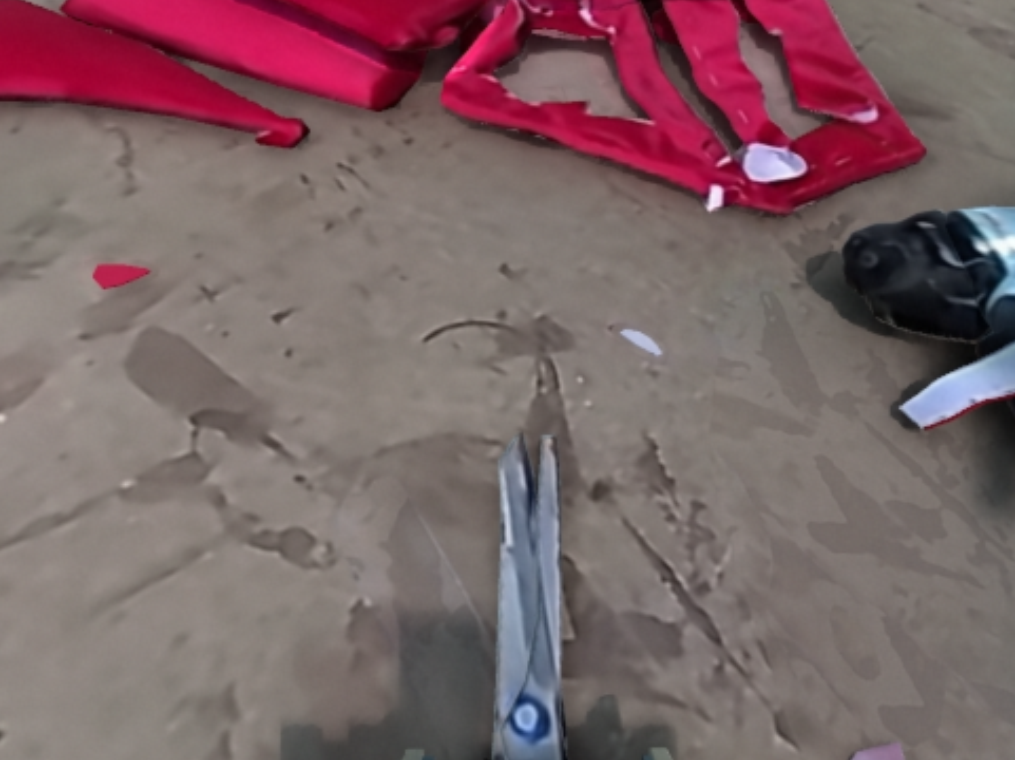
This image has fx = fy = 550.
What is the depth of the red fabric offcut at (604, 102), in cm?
31.6
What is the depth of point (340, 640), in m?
0.181
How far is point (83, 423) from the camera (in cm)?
22.1
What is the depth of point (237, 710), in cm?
17.2
